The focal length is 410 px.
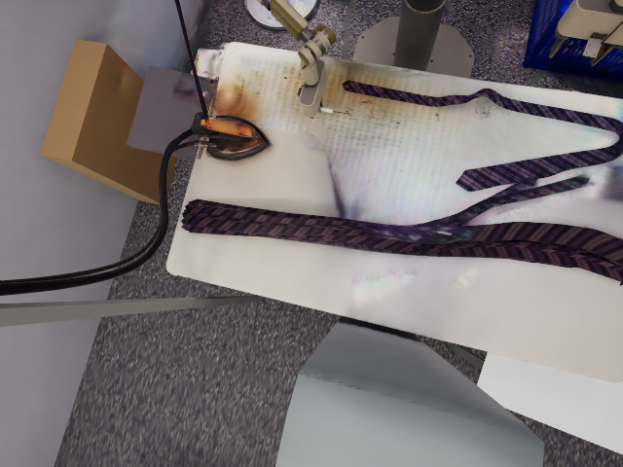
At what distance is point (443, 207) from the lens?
134.0cm

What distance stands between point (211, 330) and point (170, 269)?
38.89 inches

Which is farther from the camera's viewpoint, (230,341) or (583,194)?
(230,341)

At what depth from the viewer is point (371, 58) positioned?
2.030 m

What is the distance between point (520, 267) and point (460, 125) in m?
0.501

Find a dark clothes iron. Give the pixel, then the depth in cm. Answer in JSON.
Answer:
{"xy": [225, 142], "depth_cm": 141.6}

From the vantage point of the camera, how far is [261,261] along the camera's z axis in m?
1.387

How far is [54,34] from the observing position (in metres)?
1.642

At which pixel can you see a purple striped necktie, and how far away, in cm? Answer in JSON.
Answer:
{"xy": [486, 173], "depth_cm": 133.5}

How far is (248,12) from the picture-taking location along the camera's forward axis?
2.569 metres

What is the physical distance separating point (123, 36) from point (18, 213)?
994 mm

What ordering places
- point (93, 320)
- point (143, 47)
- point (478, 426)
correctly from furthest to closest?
1. point (93, 320)
2. point (143, 47)
3. point (478, 426)

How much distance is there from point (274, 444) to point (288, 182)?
1.521 meters

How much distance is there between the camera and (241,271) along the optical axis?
1.390m

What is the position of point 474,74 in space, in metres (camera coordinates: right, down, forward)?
(0.936, -0.913, 2.339)

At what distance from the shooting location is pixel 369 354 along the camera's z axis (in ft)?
2.515

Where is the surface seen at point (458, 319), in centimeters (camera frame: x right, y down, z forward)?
(46.5, 27.2, 128.5)

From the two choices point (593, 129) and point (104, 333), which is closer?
point (593, 129)

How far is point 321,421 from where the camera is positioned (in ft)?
1.589
